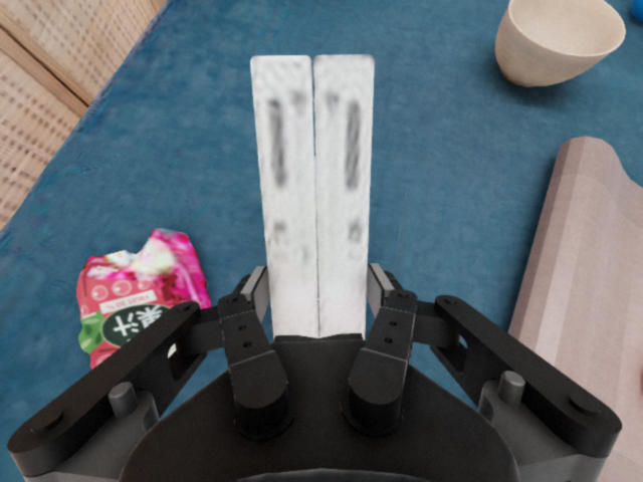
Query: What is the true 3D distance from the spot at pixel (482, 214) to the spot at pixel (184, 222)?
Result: Around 297 millimeters, point to point.
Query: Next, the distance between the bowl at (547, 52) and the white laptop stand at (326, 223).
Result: That's roughly 301 millimeters.
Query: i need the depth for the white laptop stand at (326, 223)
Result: Depth: 139 millimeters.
